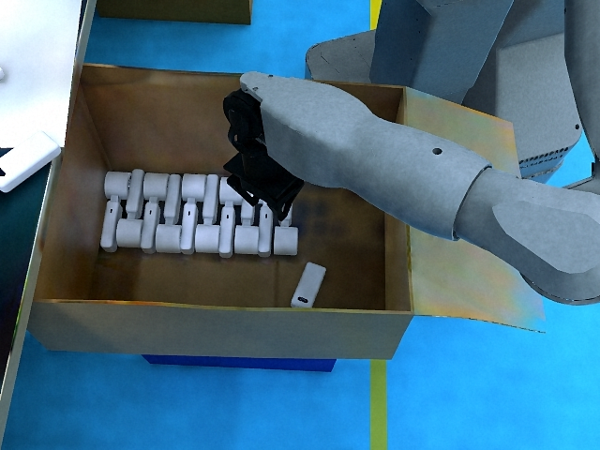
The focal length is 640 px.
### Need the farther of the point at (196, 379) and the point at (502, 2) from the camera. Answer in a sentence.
The more distant is the point at (196, 379).

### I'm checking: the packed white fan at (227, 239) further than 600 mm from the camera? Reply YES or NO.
YES

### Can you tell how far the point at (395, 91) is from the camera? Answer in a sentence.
It's roughly 1089 mm from the lens.

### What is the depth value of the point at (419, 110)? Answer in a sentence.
It's about 1074 mm away.

